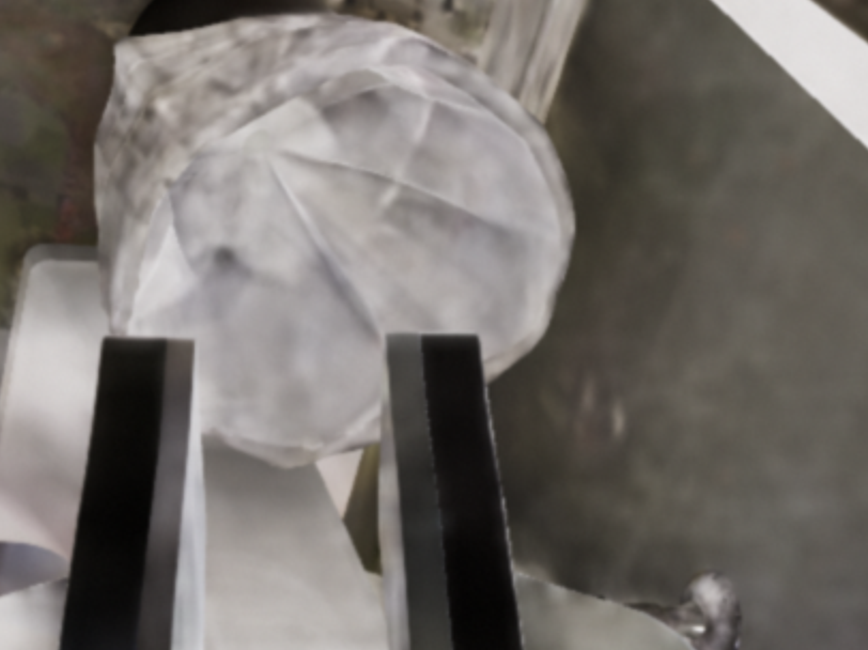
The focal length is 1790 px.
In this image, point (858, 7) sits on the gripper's right.
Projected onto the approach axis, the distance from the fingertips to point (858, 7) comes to 8.6 cm.
